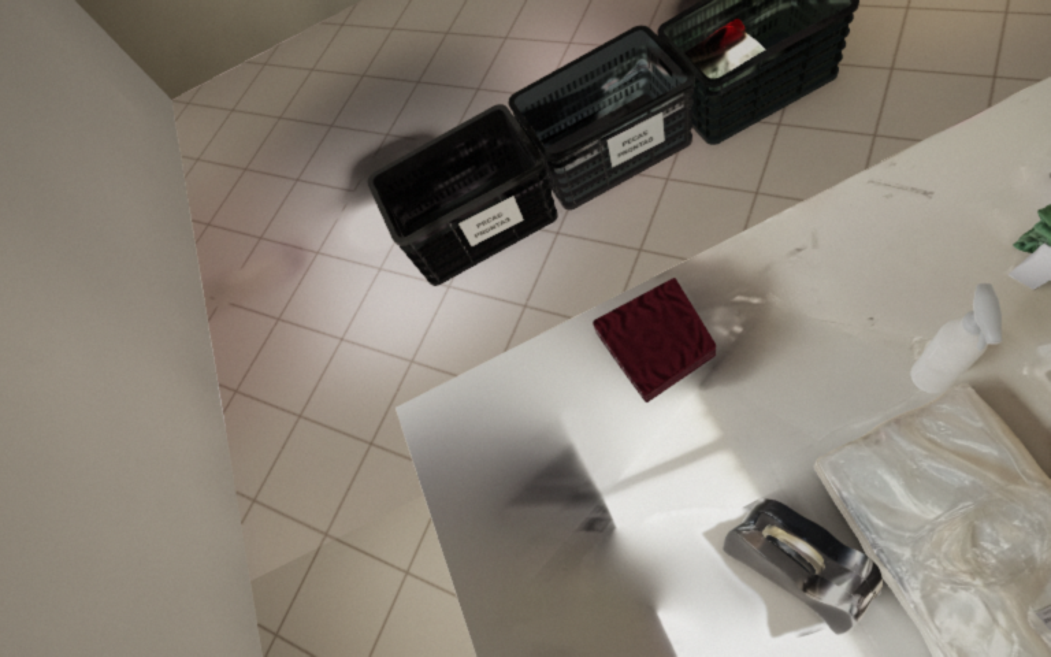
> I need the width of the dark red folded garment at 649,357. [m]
That'd be about 0.157 metres.
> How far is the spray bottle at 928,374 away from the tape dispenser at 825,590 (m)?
Approximately 0.352 metres.
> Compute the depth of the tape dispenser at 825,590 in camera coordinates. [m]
I'd estimate 0.850 metres.
